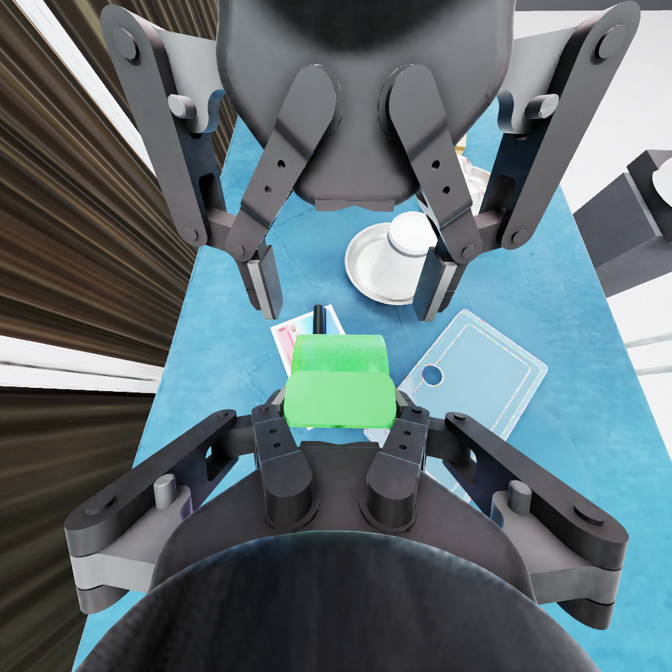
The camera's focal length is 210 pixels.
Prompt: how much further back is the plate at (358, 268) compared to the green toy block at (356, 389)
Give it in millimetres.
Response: 196

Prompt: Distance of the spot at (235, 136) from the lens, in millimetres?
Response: 411

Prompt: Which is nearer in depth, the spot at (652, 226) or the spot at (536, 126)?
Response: spot at (536, 126)

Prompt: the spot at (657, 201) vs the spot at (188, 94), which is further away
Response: spot at (657, 201)

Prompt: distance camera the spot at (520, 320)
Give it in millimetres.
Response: 284

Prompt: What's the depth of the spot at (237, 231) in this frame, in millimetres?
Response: 89

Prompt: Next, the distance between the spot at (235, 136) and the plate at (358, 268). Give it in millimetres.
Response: 382

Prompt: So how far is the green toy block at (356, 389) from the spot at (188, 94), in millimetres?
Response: 129

